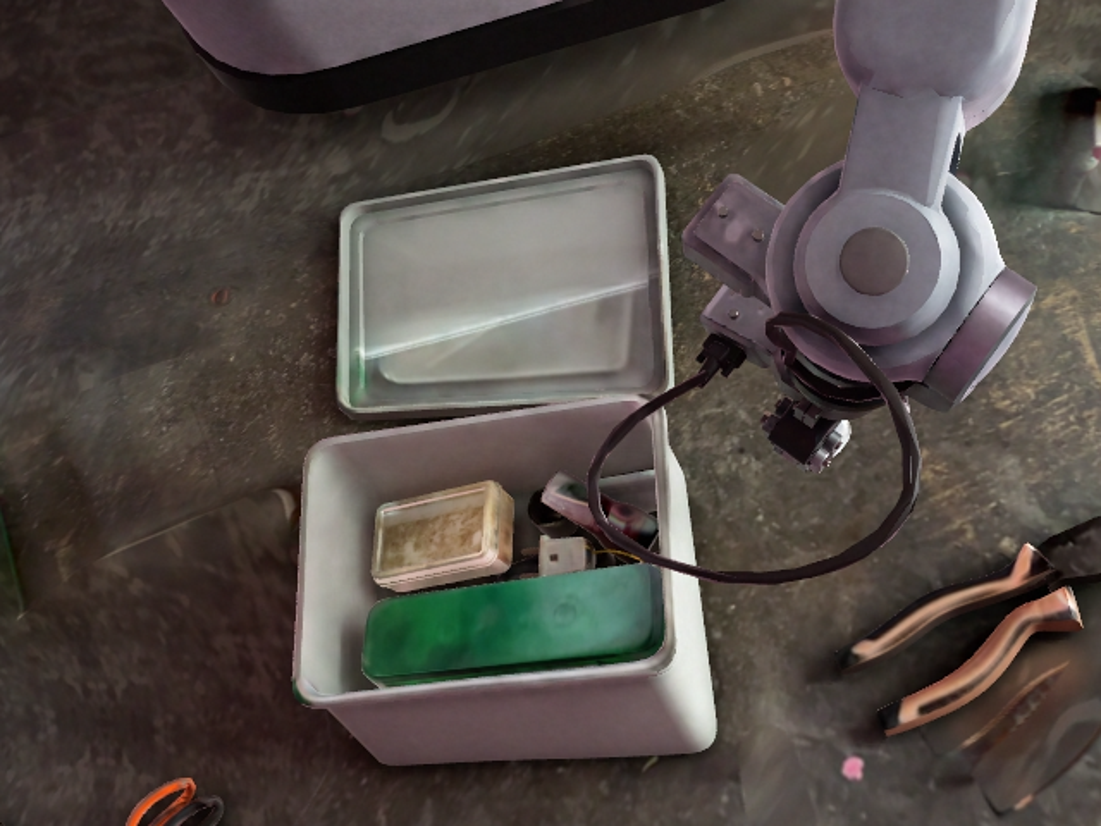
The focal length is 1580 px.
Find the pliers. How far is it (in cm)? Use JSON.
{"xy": [1022, 575], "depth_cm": 94.3}
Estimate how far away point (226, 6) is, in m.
1.168
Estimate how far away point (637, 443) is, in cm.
105.7
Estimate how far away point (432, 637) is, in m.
1.017
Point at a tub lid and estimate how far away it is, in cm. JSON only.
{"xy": [527, 265], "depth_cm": 119.7}
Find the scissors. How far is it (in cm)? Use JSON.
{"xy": [169, 814], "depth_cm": 108.1}
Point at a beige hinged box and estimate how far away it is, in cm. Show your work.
Position in the image: (461, 518)
Opposite edges: (373, 550), (512, 523)
Span in pixels = √((512 - 373)² + (550 - 523)²) = 142 px
Physical span ≈ 10.1 cm
Distance from the camera = focal length · physical span / span in pixels = 1580 · 10.1 / 142 = 112.4 cm
